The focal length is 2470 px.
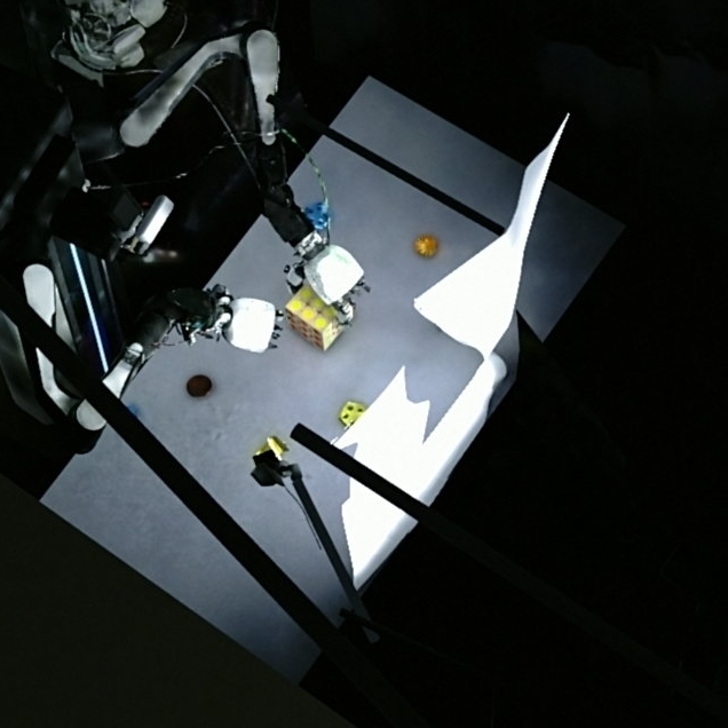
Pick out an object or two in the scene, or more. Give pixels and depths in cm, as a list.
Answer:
- white curtain [370,567]: 444.7 cm

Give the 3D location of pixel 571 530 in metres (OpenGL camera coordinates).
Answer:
(0.364, -0.292, -4.328)

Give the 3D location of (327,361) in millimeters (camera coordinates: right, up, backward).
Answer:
(-68, 5, -4649)

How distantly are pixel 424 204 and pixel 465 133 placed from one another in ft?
0.570

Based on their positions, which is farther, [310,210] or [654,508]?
[310,210]

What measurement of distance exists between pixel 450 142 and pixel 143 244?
0.847m

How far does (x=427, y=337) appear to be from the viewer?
15.292ft

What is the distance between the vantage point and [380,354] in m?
4.651

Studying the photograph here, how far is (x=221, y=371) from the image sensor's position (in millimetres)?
4648

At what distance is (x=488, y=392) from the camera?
455.2 cm

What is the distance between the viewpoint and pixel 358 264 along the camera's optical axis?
15.500 ft

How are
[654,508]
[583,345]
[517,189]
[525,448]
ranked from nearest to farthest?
[654,508] < [525,448] < [517,189] < [583,345]

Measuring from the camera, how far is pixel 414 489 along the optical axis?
14.473 feet

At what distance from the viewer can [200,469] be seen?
15.003 ft

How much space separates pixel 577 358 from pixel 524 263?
22.17 inches

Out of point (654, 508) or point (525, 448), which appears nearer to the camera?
point (654, 508)

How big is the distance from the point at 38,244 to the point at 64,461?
95.7 cm

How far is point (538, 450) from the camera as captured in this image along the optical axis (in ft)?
14.666
